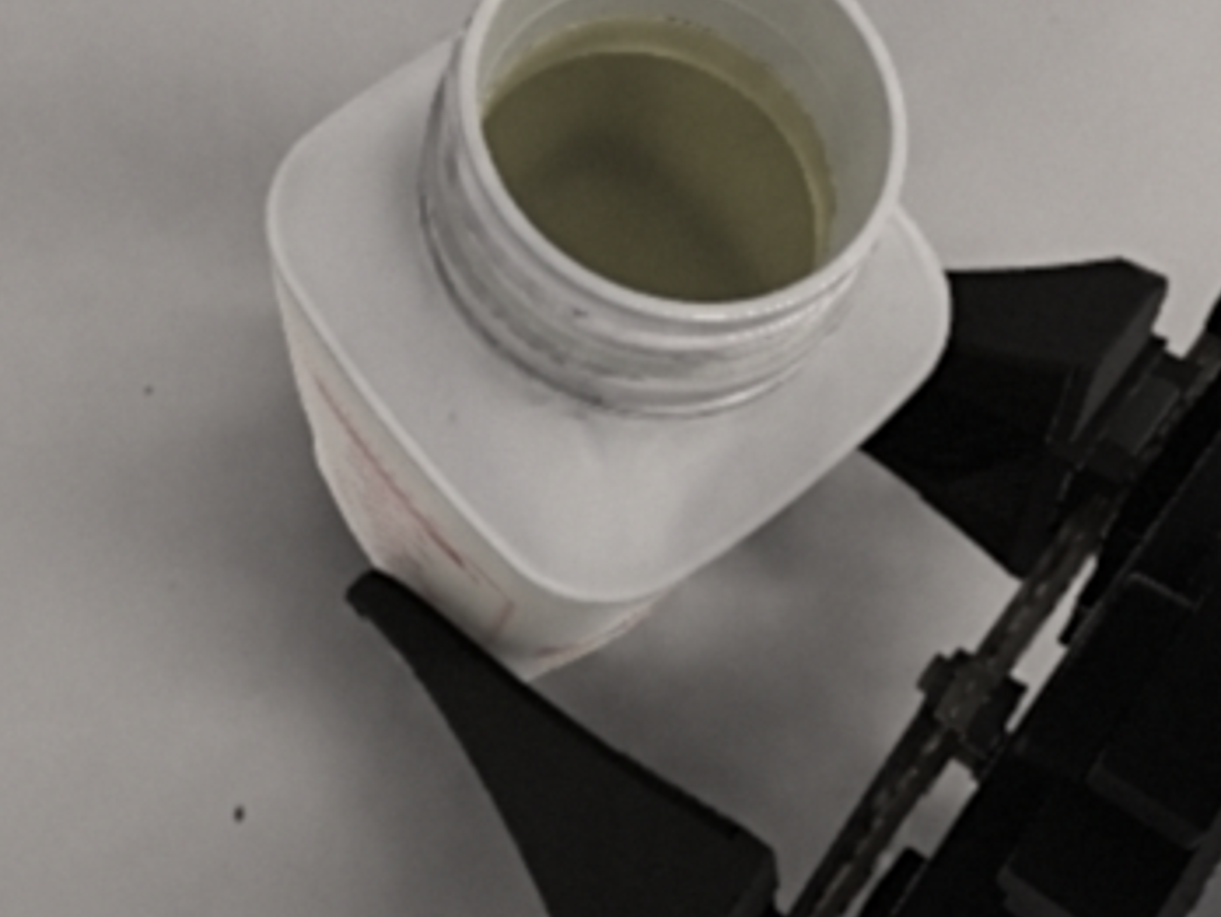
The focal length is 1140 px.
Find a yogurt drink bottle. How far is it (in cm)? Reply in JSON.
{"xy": [558, 176], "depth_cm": 15.2}
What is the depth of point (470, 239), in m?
0.091
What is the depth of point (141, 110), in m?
0.221
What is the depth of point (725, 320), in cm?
8.3
